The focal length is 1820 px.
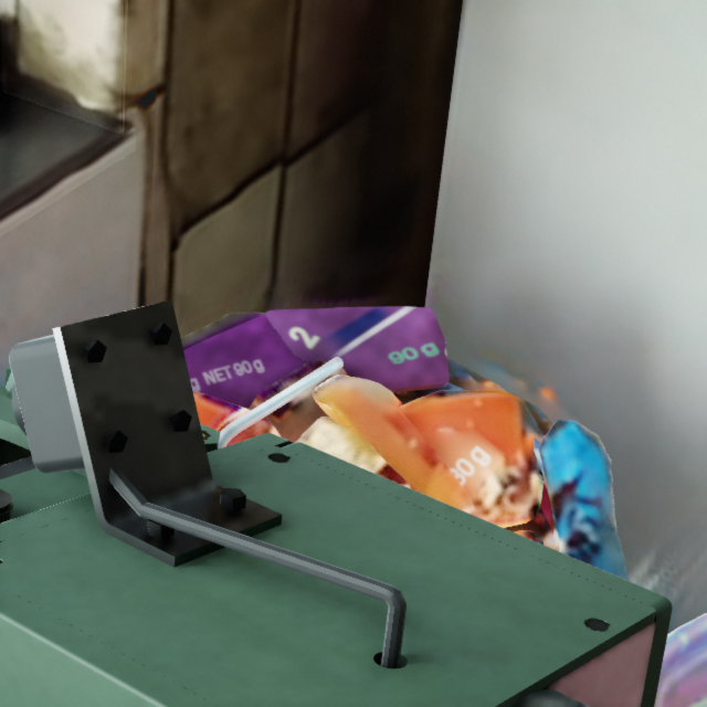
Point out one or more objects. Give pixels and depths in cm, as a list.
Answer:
- purple wrapper [367, 352]: 65.4 cm
- white drinking straw [236, 424]: 59.6 cm

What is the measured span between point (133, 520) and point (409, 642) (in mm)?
56

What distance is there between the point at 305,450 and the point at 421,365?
0.999 ft

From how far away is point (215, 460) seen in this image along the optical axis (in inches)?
13.69

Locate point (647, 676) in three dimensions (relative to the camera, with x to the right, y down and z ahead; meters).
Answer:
(0.051, 0.056, 0.313)

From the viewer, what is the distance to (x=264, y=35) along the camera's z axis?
28.96 inches

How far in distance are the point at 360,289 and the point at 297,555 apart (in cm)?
63.8

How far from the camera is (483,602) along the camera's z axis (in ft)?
0.99

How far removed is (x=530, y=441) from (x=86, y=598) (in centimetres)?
36.8

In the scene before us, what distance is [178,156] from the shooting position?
709 millimetres

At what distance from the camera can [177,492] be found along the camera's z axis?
32.5cm

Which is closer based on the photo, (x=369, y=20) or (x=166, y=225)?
(x=166, y=225)

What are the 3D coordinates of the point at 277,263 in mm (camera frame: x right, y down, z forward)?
(-34, -41, 825)

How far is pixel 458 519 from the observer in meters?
0.33

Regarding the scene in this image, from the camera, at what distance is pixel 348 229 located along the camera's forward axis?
88.3 cm

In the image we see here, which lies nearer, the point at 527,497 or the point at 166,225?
the point at 527,497

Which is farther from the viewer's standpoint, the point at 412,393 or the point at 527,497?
the point at 412,393

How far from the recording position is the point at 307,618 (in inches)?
11.48
